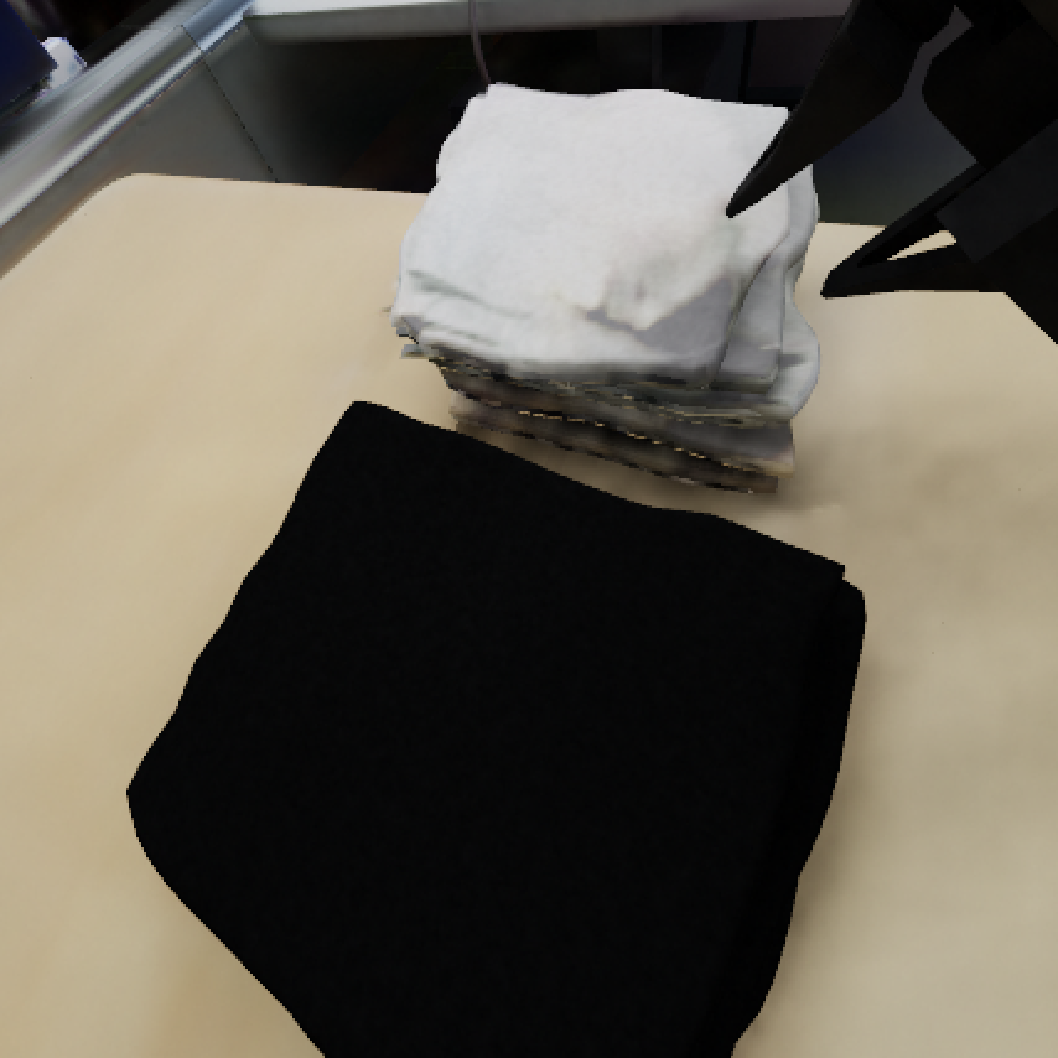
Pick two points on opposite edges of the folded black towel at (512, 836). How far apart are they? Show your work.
Physical span ~ 16.4 cm
Opposite edges: (173, 713), (742, 920)
Span in pixels = sqrt((742 - 173)**2 + (920 - 713)**2) = 605 px
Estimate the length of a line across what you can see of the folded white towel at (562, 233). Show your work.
Physical span ~ 15.9 cm
Opposite edges: (409, 225), (777, 245)
Span in pixels = sqrt((777 - 409)**2 + (245 - 225)**2) = 369 px
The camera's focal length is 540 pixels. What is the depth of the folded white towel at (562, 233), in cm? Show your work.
Distance = focal length * physical span / span in pixels = 540 * 15.9 / 369 = 23.3 cm
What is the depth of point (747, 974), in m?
0.141
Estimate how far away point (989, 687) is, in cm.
19.9
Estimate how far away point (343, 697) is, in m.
0.156
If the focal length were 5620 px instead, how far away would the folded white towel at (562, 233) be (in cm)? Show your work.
Distance = focal length * physical span / span in pixels = 5620 * 15.9 / 369 = 242.2 cm
